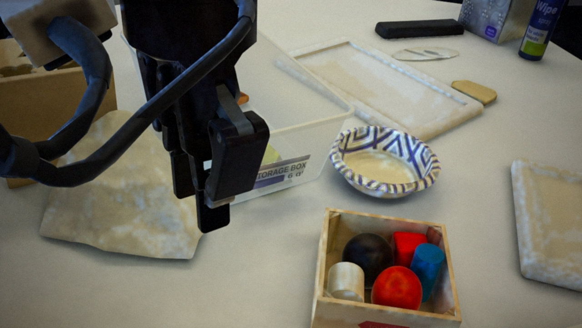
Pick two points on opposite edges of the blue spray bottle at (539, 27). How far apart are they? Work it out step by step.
True size: about 5.1 cm
Edge pixels: (528, 23), (552, 32)
Apparent size = sqrt((552 - 528)^2 + (32 - 23)^2) = 26 px
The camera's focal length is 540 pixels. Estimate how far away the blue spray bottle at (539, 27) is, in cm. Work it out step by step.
Distance from the camera = focal length * true size / apparent size = 540 * 5.1 / 26 = 105.9 cm
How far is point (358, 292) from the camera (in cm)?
51.5
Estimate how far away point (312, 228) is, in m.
0.66
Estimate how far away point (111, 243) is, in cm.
58.7
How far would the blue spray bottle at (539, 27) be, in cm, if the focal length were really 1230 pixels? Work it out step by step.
Distance from the camera = focal length * true size / apparent size = 1230 * 5.1 / 26 = 241.3 cm
